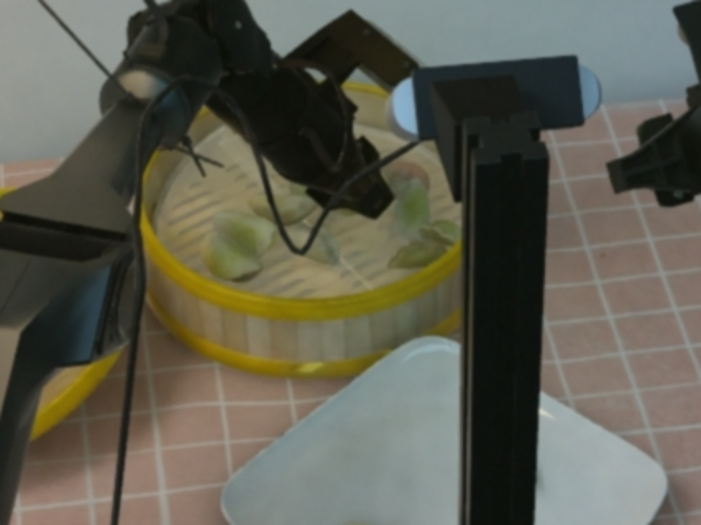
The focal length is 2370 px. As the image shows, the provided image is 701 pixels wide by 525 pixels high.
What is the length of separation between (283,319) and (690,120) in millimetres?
342

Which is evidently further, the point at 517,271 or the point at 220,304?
the point at 220,304

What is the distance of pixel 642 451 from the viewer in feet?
5.126

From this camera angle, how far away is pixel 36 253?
1312mm

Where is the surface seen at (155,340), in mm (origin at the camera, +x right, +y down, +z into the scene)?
(-139, 56, 1694)

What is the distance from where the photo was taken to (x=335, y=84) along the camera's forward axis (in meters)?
1.528

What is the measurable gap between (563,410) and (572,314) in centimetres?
12.1

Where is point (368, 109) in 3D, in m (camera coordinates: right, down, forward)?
(0.014, -0.117, 1.810)

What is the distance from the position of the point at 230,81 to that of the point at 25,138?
1.180ft

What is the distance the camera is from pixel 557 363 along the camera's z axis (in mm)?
1667

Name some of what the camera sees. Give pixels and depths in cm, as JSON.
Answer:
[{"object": "green dumpling", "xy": [419, 258], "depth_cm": 168.6}]

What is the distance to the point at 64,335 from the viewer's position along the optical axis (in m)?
1.280

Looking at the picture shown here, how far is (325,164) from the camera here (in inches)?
61.31

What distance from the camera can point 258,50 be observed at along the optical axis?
1.530 metres

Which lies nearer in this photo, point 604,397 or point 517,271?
point 517,271

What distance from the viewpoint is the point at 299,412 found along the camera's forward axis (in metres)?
1.636

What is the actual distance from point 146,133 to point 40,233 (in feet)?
0.373

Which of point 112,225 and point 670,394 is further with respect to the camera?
point 670,394
